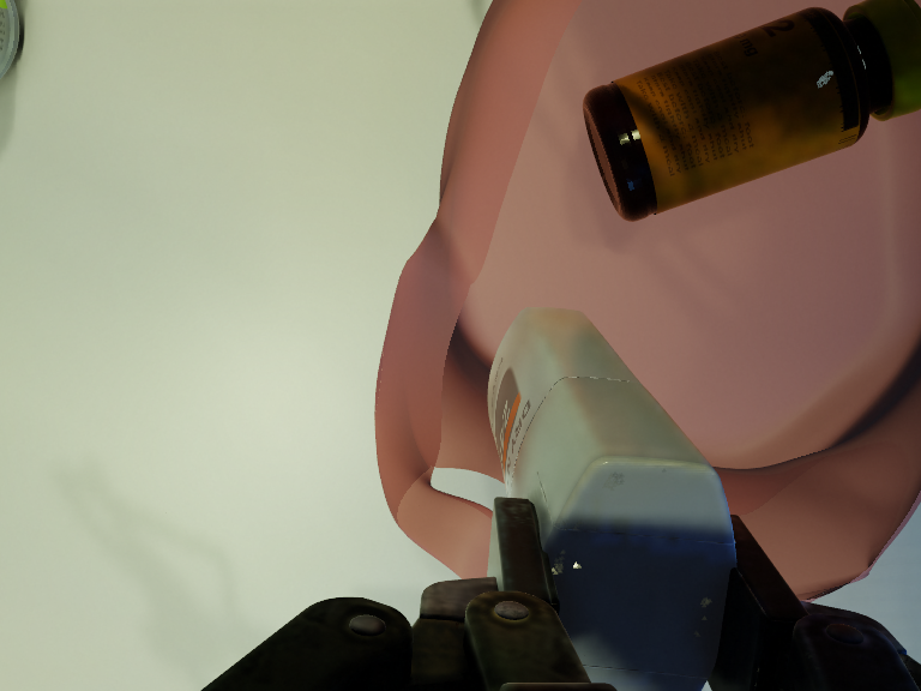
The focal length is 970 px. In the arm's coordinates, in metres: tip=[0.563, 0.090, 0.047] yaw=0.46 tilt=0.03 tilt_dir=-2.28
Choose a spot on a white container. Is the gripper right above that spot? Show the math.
White container: at (564, 347)
Going straight down, the gripper lands at: (557, 394)
Gap right in the image ≈ -0.005 m
Gap up in the image ≈ 0.026 m
Image right, in the arm's axes = (cos(yaw), sin(yaw)) = (cos(0.46), sin(0.46)) = (0.896, 0.444)
Image up, in the arm's axes = (-sin(yaw), cos(yaw)) = (-0.444, 0.896)
Move = gap right × image right + gap up × image up = -0.005 × (0.896, 0.444) + 0.026 × (-0.444, 0.896) = (-0.016, 0.021) m
Target = tip + move = (0.563, 0.090) + (-0.016, 0.021) = (0.547, 0.111) m
Distance to move = √((-0.016)² + 0.021²) = 0.026 m
Lined up (within 0.02 m)? 0.026 ≥ 0.02, so no
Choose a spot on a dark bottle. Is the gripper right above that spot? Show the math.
Dark bottle: at (721, 92)
Going straight down, the gripper lands at: (557, 394)
Gap right in the image ≈ 0.052 m
Gap up in the image ≈ 0.082 m
Image right, in the arm's axes = (cos(yaw), sin(yaw)) = (cos(0.46), sin(0.46)) = (0.896, 0.444)
Image up, in the arm's axes = (-sin(yaw), cos(yaw)) = (-0.444, 0.896)
Move = gap right × image right + gap up × image up = 0.052 × (0.896, 0.444) + 0.082 × (-0.444, 0.896) = (0.010, 0.097) m
Target = tip + move = (0.563, 0.090) + (0.010, 0.097) = (0.573, 0.187) m
Distance to move = √(0.010² + 0.097²) = 0.098 m
Lined up (within 0.02 m)? 0.098 ≥ 0.02, so no
